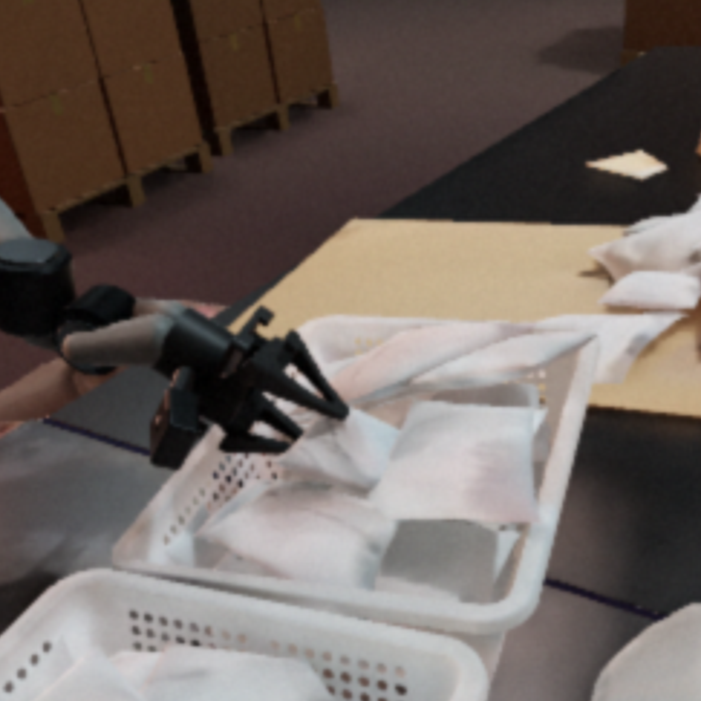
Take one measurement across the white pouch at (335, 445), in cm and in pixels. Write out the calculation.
Real size ~ 6.7 cm
Endpoints: (303, 433), (386, 464)
Size in pixels = sqrt((386 - 303)**2 + (464 - 433)**2) = 89 px
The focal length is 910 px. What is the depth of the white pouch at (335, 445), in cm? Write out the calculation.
Depth = focal length * real size / size in pixels = 910 * 6.7 / 89 = 68.5 cm
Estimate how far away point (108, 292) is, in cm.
70.0
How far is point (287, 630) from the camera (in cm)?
56.2
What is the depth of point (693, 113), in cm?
187.3
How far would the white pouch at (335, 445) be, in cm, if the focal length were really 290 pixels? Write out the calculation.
Depth = focal length * real size / size in pixels = 290 * 6.7 / 89 = 21.8 cm
